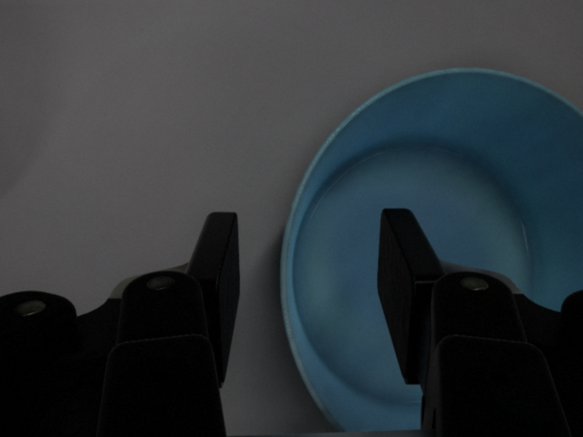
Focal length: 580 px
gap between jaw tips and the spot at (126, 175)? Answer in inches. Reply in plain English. Straight-line range from the fingertips to the spot at (126, 175): 3.1 inches.
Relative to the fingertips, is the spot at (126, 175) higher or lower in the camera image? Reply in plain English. The spot at (126, 175) is higher in the camera image.
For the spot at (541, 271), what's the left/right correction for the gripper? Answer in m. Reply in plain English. Lining my fingers up with the spot at (541, 271) takes a sideways move of 0.087 meters to the right.
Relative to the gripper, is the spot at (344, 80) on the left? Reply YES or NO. NO.
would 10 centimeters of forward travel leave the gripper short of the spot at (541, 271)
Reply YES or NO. NO.
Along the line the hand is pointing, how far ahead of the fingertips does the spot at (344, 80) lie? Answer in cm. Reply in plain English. The forward distance from the fingertips along the gripper's axis to the spot at (344, 80) is 8.6 centimeters.
